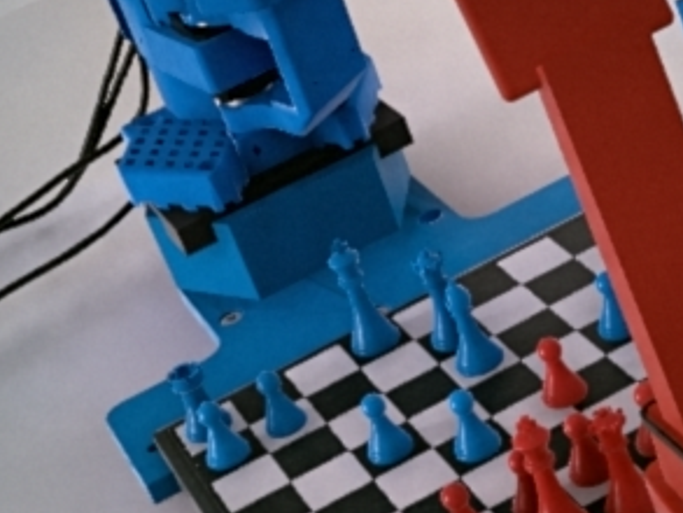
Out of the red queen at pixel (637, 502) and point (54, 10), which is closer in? red queen at pixel (637, 502)
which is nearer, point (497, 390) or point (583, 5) point (583, 5)
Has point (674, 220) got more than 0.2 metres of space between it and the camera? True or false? true
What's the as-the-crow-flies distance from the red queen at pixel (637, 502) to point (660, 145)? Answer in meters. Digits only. 0.189
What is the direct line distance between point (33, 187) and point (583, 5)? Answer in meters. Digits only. 0.601
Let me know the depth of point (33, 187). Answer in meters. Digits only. 0.966
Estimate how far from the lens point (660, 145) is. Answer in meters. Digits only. 0.401
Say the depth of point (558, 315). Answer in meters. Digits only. 0.676
